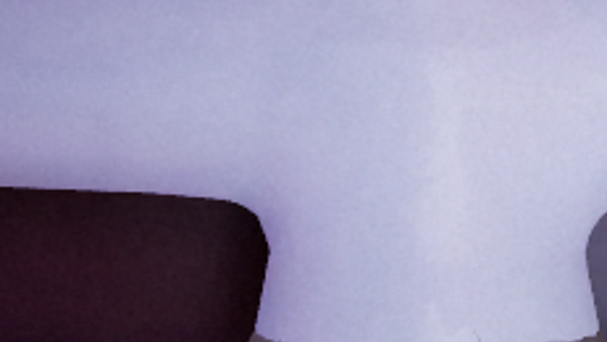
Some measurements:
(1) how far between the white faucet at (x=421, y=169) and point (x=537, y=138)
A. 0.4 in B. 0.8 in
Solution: A
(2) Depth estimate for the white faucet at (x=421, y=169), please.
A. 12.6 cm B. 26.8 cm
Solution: A
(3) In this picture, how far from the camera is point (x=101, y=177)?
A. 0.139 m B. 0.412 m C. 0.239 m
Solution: A
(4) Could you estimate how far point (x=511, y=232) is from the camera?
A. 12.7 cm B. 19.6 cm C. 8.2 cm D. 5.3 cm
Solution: A
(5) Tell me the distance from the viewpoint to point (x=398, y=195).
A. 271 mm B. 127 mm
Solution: B
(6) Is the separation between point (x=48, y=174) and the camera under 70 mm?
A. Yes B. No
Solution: B
